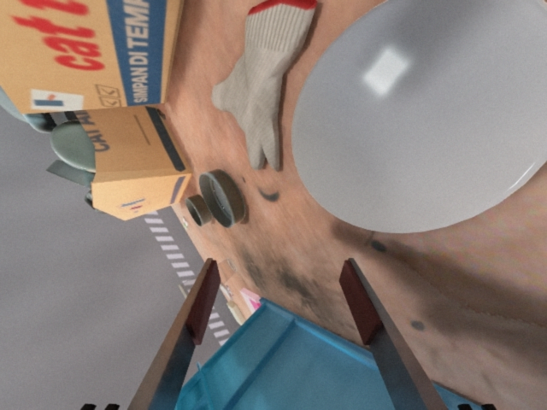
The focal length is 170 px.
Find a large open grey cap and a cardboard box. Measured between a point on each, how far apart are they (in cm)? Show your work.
Large open grey cap: at (225, 194), depth ≈ 27.7 cm
Cardboard box: at (126, 187), depth ≈ 37.0 cm
Offset across the image ≈ 25.0 cm
Depth offset = 37.0 - 27.7 = 9.3 cm
Distance = √(offset across the image² + depth offset²) = √(25.0² + 9.3²) = 26.7 cm
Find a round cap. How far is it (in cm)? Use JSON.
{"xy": [73, 139], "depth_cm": 30.6}
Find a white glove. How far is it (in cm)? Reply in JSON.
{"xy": [279, 22], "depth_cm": 12.1}
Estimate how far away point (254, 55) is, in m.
0.144
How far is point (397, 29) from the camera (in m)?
0.068
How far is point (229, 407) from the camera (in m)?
0.246
